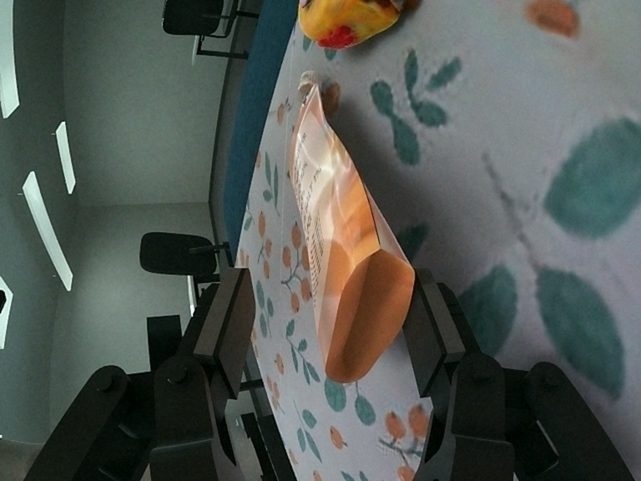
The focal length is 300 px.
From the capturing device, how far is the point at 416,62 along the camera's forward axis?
0.402ft

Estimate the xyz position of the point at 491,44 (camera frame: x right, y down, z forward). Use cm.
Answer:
(6.5, -7.4, 8.6)

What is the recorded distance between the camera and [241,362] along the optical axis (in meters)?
0.084

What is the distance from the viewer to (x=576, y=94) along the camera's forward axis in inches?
2.46

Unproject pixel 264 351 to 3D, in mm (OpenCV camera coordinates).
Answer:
(-74, 147, 379)

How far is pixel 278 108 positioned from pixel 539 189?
10.46 inches

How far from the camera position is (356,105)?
0.555 feet

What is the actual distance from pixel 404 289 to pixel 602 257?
2.49 inches

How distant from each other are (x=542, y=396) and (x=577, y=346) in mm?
35

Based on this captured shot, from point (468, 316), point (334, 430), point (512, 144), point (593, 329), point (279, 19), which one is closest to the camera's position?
point (593, 329)

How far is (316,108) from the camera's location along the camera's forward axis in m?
0.152

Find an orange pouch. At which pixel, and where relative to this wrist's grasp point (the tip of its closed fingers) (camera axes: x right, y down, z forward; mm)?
[359,281], offset (9, -6, -7)

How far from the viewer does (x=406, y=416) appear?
14.0 centimetres

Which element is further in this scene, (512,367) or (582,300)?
(512,367)

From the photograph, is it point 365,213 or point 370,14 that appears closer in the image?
point 365,213

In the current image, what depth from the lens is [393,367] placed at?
0.495 ft

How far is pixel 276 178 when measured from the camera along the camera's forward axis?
29.8cm

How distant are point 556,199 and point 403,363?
0.107 m
